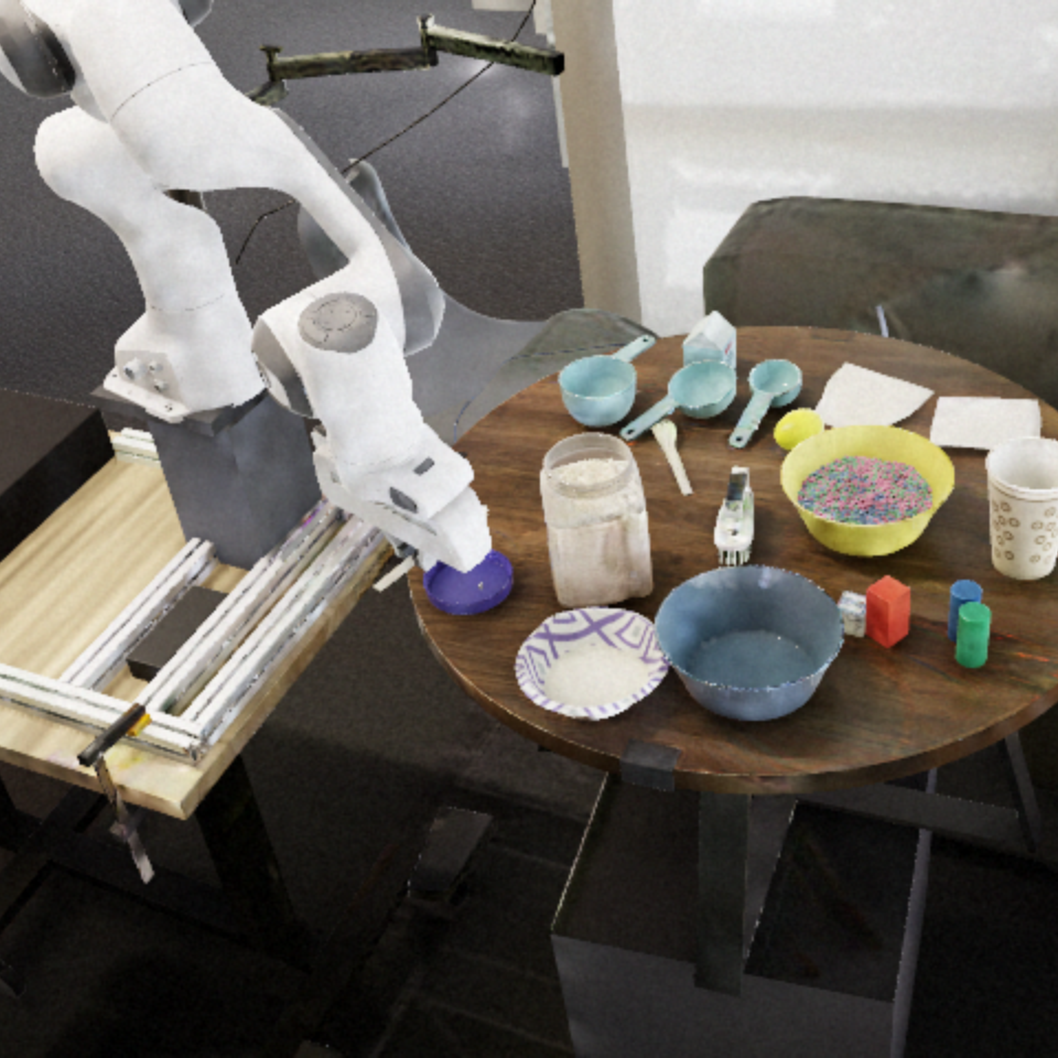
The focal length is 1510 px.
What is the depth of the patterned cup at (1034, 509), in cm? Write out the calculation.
Real size ≈ 14.3 cm
Edges: (1034, 436), (1034, 579)
Size in pixels = 579 - 436 = 143 px
Distance from the camera = focal length × real size / size in pixels = 1510 × 14.3 / 143 = 151.0 cm
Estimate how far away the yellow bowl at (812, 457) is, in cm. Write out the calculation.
Real size ≈ 16.8 cm
Edges: (785, 490), (952, 490)
Size in pixels = 952 - 785 = 167 px
Distance from the camera = focal length × real size / size in pixels = 1510 × 16.8 / 167 = 151.9 cm
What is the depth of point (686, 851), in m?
1.863
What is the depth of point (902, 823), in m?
1.850
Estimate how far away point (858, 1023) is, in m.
1.712
